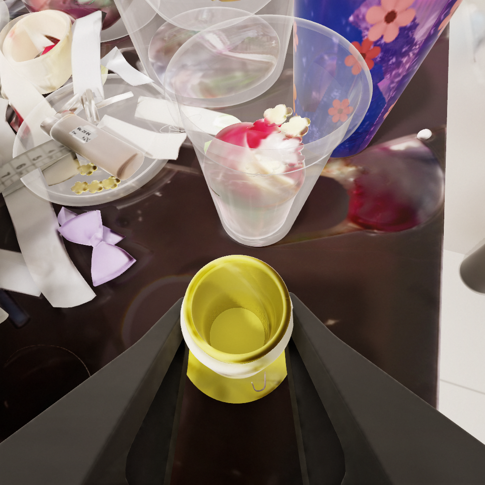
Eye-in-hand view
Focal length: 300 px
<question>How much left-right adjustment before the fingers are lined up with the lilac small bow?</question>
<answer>To line the gripper up with the lilac small bow, it needs to move 7 centimeters left.</answer>
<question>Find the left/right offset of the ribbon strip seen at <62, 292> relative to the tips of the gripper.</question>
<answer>Seen from the wrist camera, the ribbon strip seen at <62, 292> is offset from the fingertips by 10 centimeters left.</answer>
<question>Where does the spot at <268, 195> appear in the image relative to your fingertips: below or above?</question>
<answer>In the image, the spot at <268, 195> is above the fingertips.</answer>
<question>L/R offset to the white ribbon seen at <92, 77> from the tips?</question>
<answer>The TCP must translate sideways to align with the white ribbon seen at <92, 77>, by 11 centimeters left.</answer>
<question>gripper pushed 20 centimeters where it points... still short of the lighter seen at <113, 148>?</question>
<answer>no</answer>
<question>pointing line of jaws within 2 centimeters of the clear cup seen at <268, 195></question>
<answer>no</answer>
